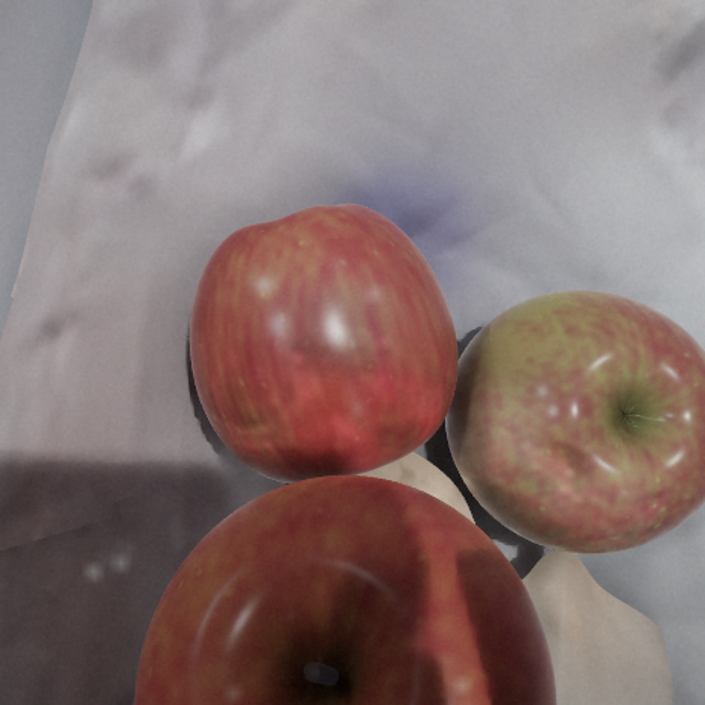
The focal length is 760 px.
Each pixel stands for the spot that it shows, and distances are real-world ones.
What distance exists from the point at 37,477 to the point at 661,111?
0.671 ft

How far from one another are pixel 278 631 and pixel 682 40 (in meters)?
0.19

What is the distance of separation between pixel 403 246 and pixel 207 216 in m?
0.06

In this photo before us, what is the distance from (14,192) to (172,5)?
0.193 feet

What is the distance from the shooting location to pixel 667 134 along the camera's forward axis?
9.11 inches

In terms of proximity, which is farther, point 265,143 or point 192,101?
point 265,143

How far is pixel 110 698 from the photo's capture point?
7.65 inches

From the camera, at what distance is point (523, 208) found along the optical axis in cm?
25.9

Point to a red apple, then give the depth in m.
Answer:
(327, 339), 0.184 m

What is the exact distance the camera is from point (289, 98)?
218 mm

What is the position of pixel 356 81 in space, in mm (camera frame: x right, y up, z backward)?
(1, 81, -222)

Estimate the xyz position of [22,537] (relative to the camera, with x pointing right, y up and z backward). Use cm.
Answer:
(-7.9, -4.4, -18.6)

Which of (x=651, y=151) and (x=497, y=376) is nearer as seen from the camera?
(x=497, y=376)

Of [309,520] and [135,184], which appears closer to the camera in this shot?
[309,520]

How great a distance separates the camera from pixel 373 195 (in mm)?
252

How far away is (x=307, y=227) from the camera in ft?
0.63

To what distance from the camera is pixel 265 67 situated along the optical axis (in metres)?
0.21

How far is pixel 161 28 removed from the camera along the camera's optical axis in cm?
18.2
